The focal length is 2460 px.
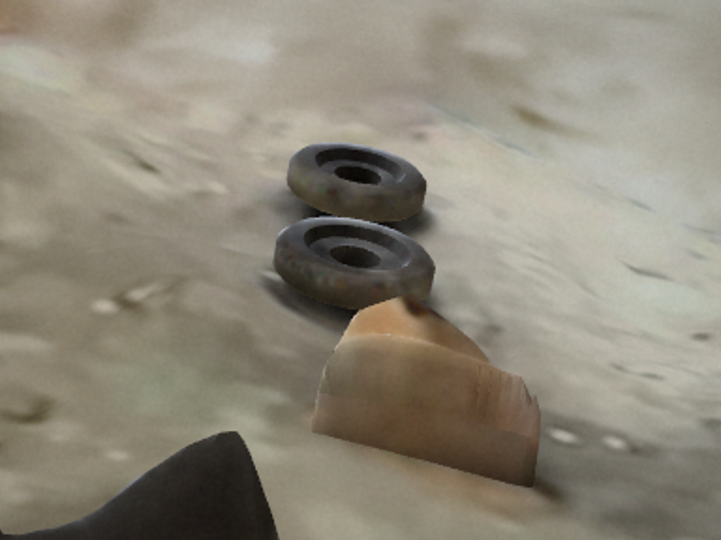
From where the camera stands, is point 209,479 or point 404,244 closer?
point 209,479

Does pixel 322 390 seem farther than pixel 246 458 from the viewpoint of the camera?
Yes

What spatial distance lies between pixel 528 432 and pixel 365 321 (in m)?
0.033

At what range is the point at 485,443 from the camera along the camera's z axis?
378 mm

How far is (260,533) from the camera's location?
30.1 centimetres

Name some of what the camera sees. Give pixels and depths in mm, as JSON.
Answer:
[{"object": "rubber bush", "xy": [342, 169], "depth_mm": 479}, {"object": "orange scrap", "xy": [404, 349], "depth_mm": 384}]

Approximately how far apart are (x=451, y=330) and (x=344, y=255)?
0.055m

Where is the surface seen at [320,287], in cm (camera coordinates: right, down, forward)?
(-0.7, 0.3, 42.7)

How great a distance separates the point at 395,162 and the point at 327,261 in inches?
2.21

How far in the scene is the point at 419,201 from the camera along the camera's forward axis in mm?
472

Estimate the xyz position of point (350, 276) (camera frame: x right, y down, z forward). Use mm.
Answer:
(-2, 1, 426)

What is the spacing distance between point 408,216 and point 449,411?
97 mm

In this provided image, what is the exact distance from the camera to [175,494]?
29.6cm

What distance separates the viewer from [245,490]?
11.94 inches

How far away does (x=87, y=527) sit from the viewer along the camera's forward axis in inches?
11.49

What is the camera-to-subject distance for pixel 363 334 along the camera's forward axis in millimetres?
387

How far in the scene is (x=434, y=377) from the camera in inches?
15.02

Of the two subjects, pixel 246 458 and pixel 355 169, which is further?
pixel 355 169
